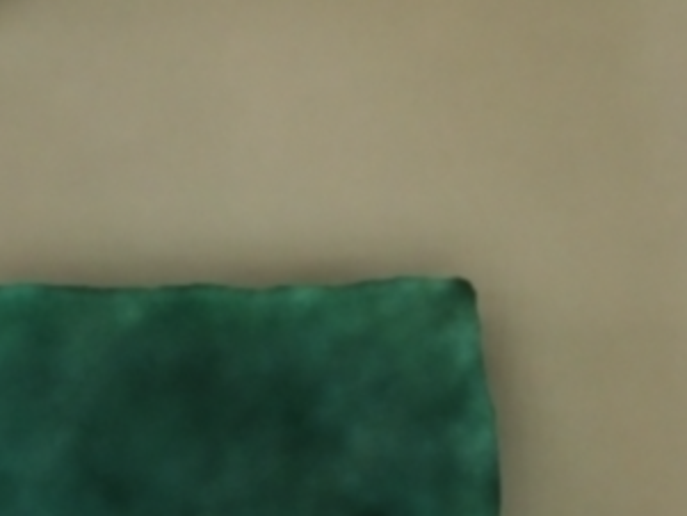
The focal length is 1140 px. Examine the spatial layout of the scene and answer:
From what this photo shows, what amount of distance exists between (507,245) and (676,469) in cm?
3.6

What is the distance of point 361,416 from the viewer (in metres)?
0.12

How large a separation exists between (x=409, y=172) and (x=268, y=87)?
2.3cm

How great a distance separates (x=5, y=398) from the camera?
0.12 metres

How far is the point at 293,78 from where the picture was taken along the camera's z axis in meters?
0.16

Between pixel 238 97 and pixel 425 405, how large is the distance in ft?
0.19

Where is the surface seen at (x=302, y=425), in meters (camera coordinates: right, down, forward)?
(-0.004, 0.018, 0.123)

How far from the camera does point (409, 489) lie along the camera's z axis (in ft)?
0.40

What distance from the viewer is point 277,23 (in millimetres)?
167

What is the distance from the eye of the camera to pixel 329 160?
15.9cm

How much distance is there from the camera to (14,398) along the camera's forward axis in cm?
12.3

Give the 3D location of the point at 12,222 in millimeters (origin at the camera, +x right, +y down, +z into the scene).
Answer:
(-45, -5, 153)

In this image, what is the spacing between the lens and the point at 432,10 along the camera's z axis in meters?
0.17

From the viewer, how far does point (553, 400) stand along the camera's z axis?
0.482 ft

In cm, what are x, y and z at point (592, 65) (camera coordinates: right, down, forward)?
(3.5, -2.7, 16.7)
